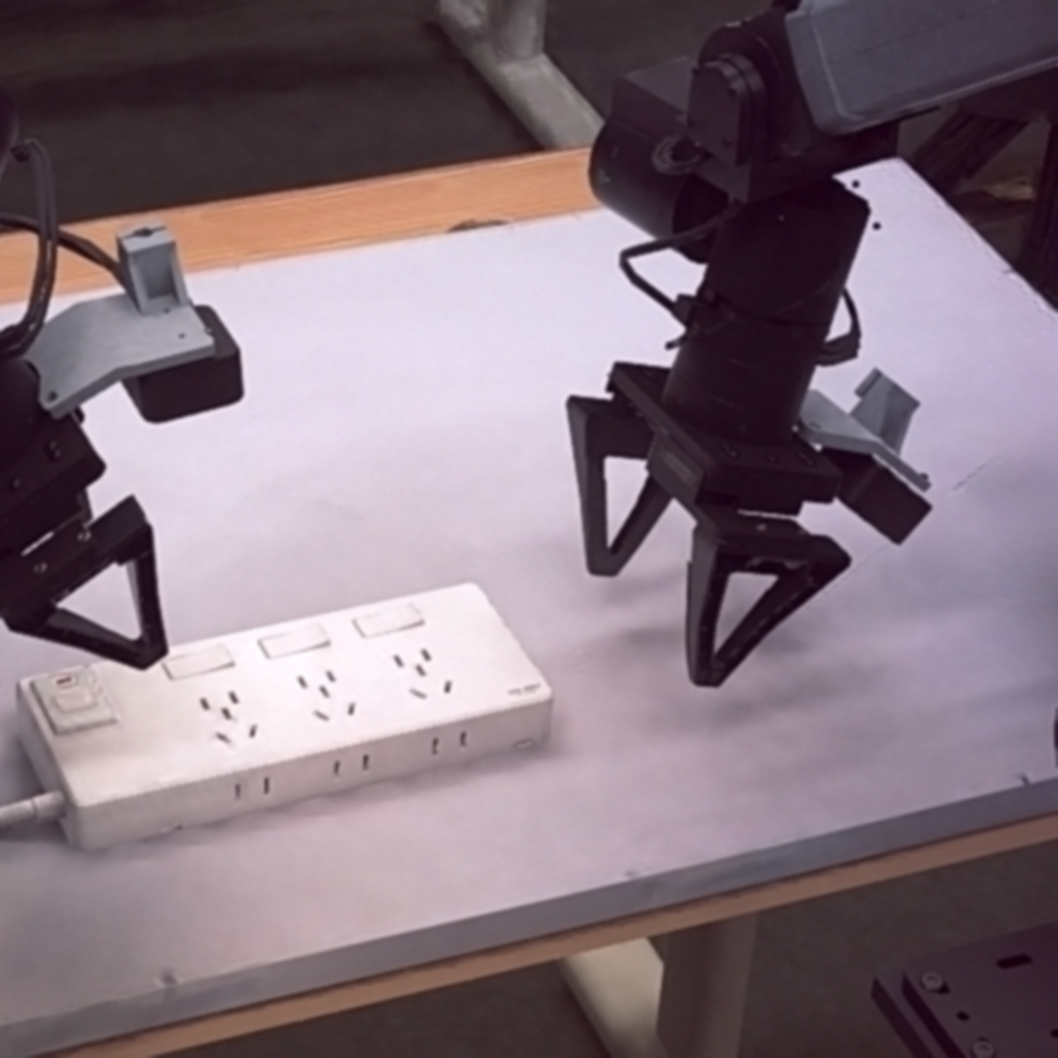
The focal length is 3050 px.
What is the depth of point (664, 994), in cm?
200.2
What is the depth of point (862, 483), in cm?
129.8
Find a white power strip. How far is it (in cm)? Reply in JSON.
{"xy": [125, 755], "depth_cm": 125.4}
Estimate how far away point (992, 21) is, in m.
1.087
